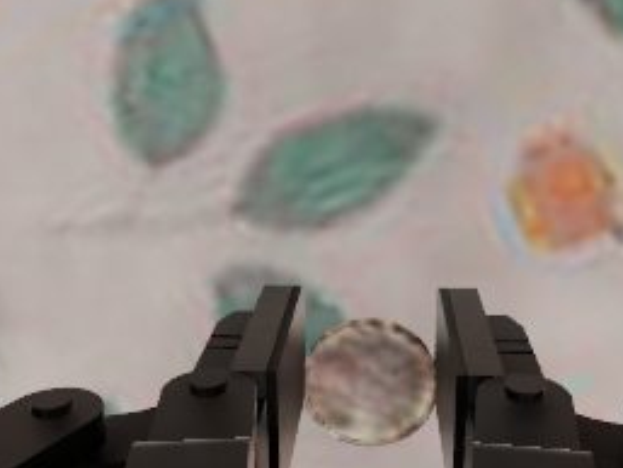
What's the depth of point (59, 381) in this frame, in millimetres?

215 millimetres

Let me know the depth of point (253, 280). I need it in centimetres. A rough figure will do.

21 centimetres

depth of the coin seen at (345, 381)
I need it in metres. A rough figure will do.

0.16 metres

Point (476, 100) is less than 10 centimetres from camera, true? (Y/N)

N

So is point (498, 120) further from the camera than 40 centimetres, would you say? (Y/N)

N

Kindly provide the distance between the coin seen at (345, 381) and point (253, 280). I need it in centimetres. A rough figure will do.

5 centimetres

